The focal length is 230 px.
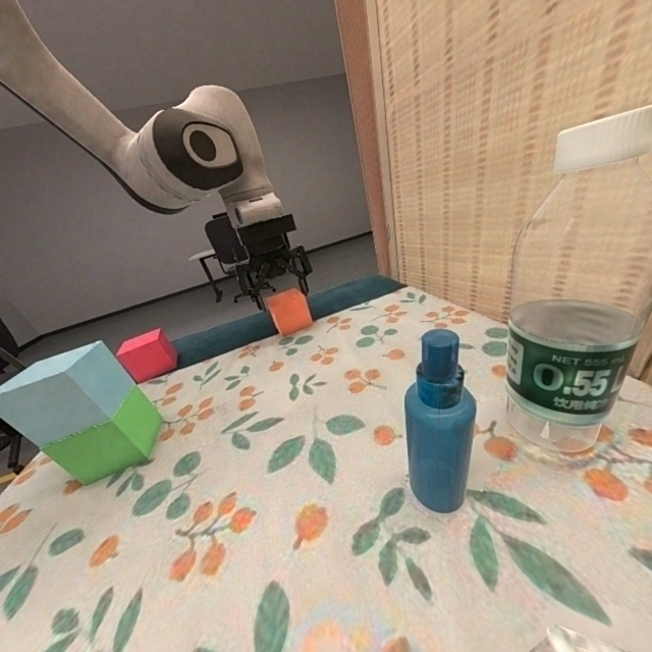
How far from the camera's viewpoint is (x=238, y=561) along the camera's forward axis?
17.9cm

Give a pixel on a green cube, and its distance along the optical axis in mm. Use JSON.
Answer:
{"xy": [88, 462], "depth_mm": 266}

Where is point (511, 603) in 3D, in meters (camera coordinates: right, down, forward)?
(0.105, 0.157, 0.133)

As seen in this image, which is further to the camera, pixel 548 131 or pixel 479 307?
pixel 479 307

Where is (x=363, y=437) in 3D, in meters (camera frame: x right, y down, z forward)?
(0.039, 0.117, 0.245)

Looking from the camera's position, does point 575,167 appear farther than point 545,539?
No

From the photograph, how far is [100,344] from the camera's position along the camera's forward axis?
0.284 metres

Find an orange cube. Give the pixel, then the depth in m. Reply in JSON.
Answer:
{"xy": [287, 315], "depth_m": 0.472}

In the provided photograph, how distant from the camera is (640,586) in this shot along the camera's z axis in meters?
0.128

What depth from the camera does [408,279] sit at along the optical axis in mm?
658

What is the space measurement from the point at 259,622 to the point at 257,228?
0.404 metres

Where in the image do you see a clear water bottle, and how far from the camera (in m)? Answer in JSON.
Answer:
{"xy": [584, 330], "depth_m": 0.134}

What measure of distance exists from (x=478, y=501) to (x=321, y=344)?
29.5 centimetres

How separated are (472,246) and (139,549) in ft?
2.044

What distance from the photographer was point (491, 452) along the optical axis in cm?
20.3

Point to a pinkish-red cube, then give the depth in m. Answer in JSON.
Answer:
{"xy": [151, 347], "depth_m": 0.453}

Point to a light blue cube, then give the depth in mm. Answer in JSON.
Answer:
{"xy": [52, 385], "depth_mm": 228}

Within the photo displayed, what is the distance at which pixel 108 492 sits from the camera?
0.261 m

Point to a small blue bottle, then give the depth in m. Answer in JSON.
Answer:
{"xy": [445, 438], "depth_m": 0.138}

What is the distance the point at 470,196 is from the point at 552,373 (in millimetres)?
394

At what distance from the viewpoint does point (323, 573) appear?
16.2 centimetres

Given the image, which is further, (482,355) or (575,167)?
(482,355)

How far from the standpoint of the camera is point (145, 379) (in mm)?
464
